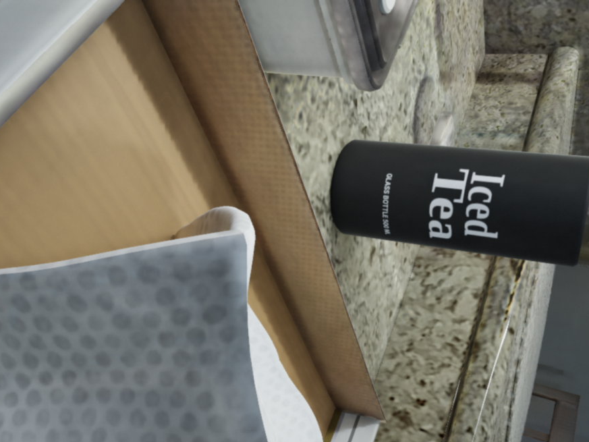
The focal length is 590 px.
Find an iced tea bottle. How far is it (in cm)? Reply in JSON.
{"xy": [388, 190], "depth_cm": 39.8}
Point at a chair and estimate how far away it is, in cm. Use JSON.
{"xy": [560, 436], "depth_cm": 147.8}
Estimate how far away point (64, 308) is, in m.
0.136
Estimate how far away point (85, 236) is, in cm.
21.9
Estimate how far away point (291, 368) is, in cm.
40.0
